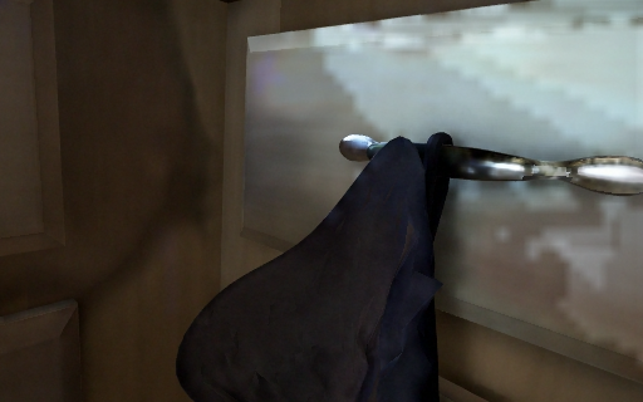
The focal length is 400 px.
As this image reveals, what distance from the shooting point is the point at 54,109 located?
0.21 m

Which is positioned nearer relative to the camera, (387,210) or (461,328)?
(387,210)

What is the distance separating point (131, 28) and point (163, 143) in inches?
2.80

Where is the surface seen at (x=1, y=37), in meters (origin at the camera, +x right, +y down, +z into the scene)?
(-0.145, -0.074, 0.181)

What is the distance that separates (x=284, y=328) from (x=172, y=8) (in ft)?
0.71

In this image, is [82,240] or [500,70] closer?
[500,70]

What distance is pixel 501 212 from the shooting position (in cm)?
15.9

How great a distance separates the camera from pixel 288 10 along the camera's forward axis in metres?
0.25

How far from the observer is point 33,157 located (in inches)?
7.79

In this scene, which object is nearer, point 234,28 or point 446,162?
point 446,162

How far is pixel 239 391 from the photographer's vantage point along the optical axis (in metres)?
0.16

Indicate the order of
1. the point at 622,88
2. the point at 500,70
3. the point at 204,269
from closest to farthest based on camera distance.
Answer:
the point at 622,88 < the point at 500,70 < the point at 204,269

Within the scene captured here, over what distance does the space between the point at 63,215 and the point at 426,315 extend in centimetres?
19.9

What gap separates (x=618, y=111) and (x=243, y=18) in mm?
230

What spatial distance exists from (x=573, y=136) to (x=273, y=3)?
7.67 inches

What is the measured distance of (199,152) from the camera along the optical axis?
287mm

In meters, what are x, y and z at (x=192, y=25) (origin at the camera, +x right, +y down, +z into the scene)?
(-0.086, -0.117, 0.266)

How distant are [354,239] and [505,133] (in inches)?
2.87

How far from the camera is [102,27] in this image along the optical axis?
22.5 cm

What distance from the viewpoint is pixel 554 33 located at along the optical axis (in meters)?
0.14

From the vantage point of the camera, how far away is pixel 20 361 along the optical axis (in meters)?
0.21

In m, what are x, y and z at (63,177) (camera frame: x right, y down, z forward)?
(-0.145, -0.013, 0.224)

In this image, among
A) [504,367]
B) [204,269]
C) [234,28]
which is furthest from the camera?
[204,269]
